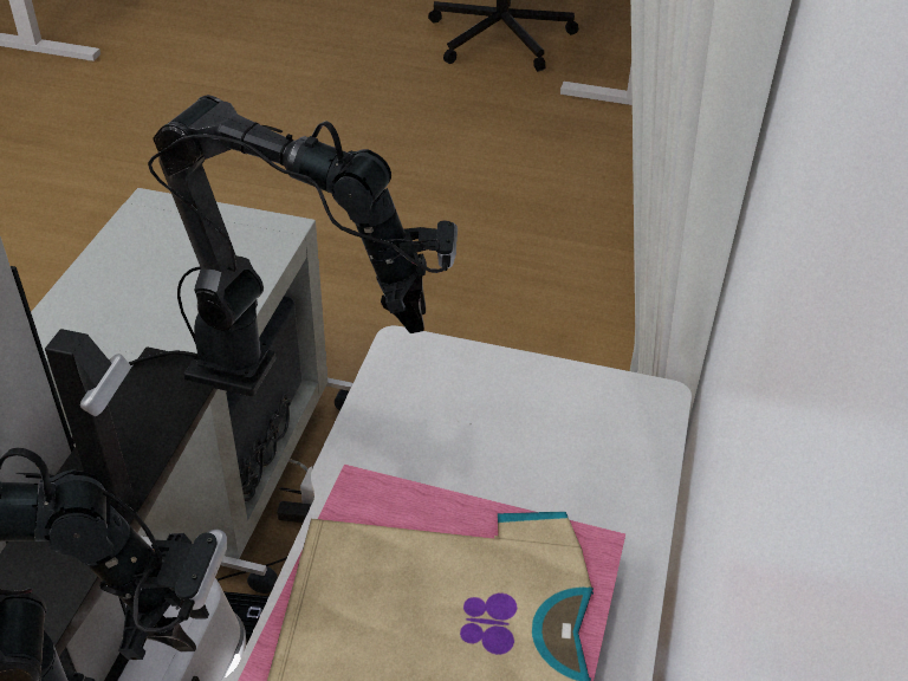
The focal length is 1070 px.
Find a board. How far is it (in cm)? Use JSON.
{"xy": [364, 497], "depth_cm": 164.7}
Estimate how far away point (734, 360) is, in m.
1.42
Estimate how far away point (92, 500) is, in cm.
104.6
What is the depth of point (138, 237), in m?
2.43
